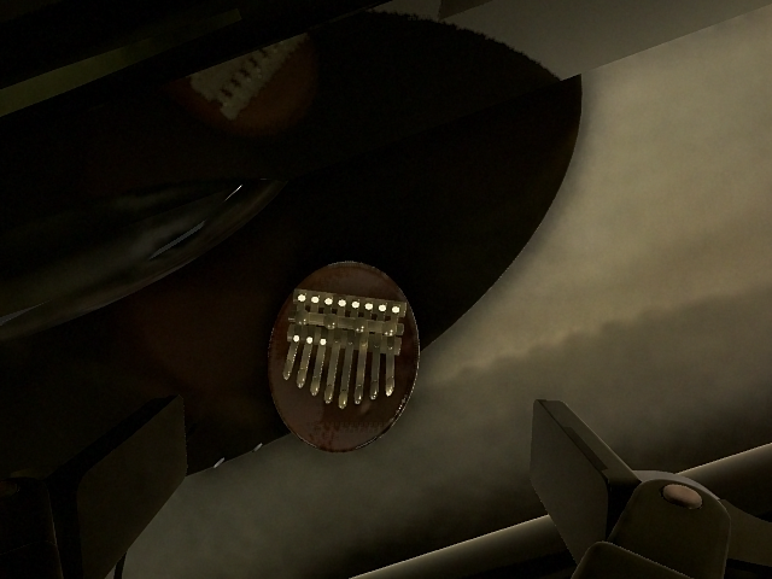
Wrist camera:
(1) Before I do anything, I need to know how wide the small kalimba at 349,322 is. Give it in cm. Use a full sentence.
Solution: The width across the small kalimba at 349,322 works out to 5.6 centimeters.
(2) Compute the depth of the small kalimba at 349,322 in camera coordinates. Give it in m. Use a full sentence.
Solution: The distance between the lens and the small kalimba at 349,322 is 0.156 meters.
